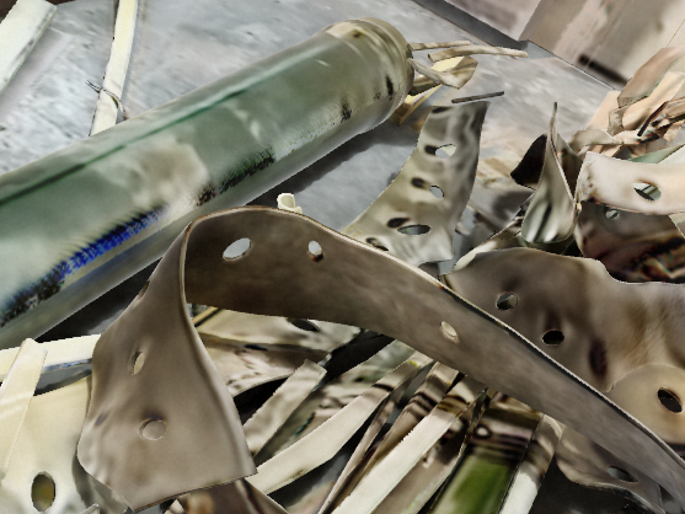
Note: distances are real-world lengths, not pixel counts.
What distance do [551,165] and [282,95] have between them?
0.115 metres

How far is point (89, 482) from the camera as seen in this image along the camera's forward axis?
10.52 inches

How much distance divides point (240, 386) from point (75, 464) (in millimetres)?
65

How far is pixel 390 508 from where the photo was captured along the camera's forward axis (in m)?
0.313

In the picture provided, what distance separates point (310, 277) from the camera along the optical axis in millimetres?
312

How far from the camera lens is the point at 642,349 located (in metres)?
0.362

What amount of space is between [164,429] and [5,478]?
5.3cm

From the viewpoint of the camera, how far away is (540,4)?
59.1cm

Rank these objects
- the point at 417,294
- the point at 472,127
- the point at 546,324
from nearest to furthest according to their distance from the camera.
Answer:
1. the point at 417,294
2. the point at 546,324
3. the point at 472,127

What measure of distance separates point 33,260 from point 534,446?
0.593 ft

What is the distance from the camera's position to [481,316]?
30.0 centimetres

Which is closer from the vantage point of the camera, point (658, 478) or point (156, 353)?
point (156, 353)

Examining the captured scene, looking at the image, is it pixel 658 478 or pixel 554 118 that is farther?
pixel 554 118

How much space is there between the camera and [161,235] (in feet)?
1.122

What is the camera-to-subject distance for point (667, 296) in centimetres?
35.8

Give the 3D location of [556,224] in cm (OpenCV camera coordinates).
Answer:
(8.7, -1.3, 39.8)

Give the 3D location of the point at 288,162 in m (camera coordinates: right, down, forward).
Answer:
(-0.023, -0.040, 0.404)

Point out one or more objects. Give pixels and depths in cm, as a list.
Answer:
- green bamboo tube [43,261]: 29.4 cm
